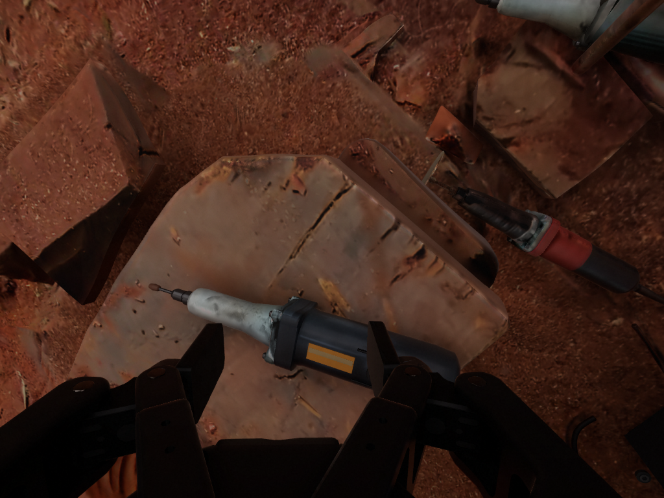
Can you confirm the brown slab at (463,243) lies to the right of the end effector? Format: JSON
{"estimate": true}
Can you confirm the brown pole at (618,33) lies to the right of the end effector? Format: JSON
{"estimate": true}
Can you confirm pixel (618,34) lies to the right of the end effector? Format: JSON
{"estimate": true}
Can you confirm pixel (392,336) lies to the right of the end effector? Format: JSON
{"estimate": true}
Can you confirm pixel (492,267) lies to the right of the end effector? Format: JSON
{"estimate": true}
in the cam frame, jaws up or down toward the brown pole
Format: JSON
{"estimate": "up"}
